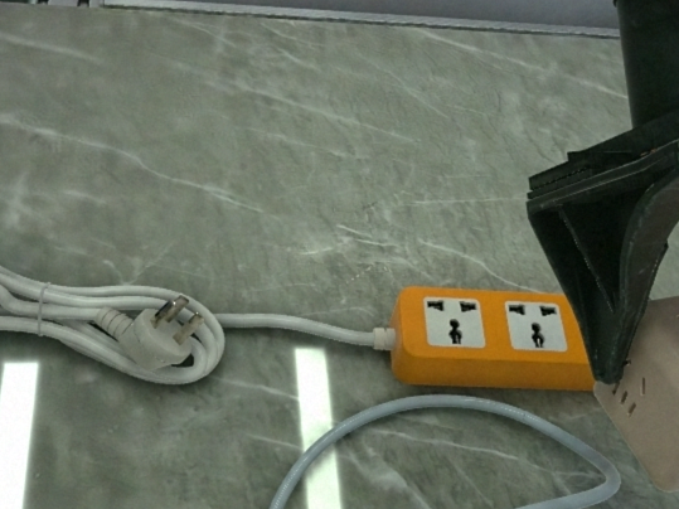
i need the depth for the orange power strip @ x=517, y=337 I'd say 50.9 cm.
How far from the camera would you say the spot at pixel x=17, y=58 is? It's 64.2 cm away.
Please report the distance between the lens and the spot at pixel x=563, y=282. 36.7 cm from the camera.
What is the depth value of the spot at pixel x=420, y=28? Estimated at 72.6 cm.
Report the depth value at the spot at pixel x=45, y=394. About 48.5 cm from the camera.
